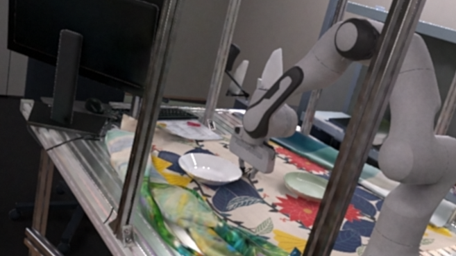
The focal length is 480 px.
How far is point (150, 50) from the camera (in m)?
1.473
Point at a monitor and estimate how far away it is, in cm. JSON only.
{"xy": [68, 23], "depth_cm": 153.1}
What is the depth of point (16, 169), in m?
2.763
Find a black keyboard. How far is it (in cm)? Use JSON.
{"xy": [166, 114], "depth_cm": 193.8}
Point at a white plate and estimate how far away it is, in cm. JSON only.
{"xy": [195, 162], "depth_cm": 156.5}
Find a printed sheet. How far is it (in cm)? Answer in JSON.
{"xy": [181, 128], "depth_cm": 188.1}
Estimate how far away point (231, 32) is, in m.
1.879
